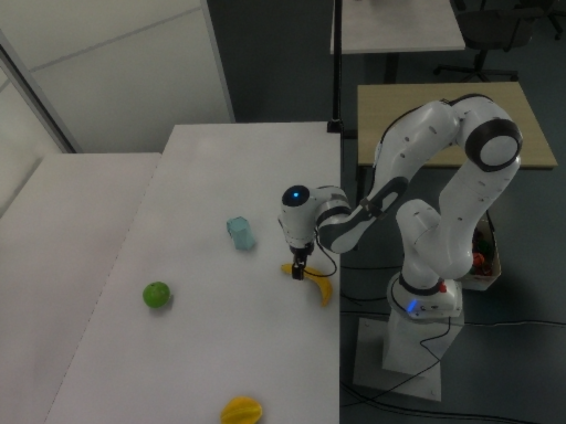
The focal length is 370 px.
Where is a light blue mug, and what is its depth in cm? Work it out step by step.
Pixel: (244, 234)
Edge pixels: (234, 218), (248, 249)
Size in the image = sqrt((248 - 234)^2 + (249 - 218)^2) = 34 px
Real size ≈ 12.1 cm
Distance = focal length * real size / size in the image = 370 * 12.1 / 34 = 131.7 cm
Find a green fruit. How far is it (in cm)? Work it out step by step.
Pixel: (158, 294)
Edge pixels: (142, 294), (169, 294)
Size in the image = 169 - 142 = 27 px
Real size ≈ 8.1 cm
Distance = focal length * real size / size in the image = 370 * 8.1 / 27 = 111.0 cm
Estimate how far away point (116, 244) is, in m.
1.395
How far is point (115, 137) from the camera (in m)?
2.133
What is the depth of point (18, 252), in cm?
142.2
